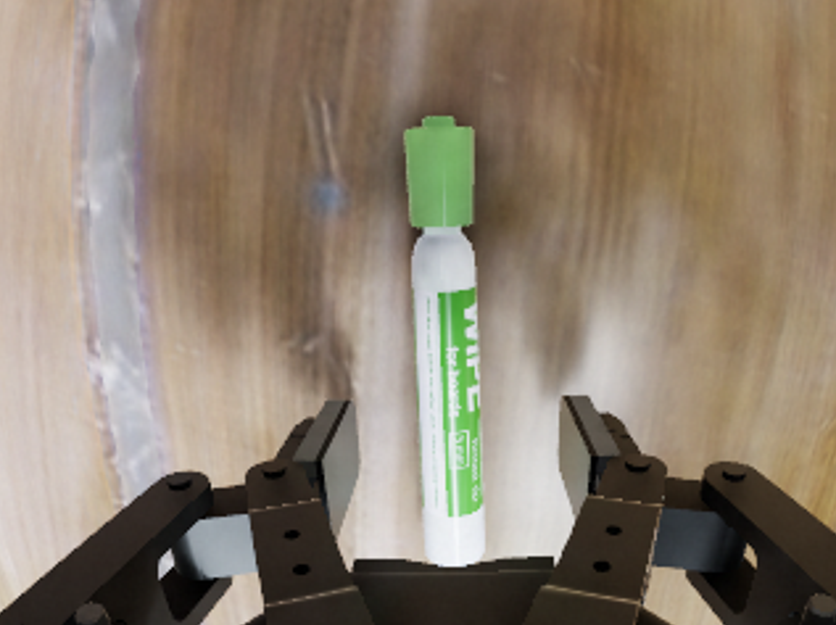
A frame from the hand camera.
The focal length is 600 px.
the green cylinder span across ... 1.6 cm
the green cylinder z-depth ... 13.8 cm
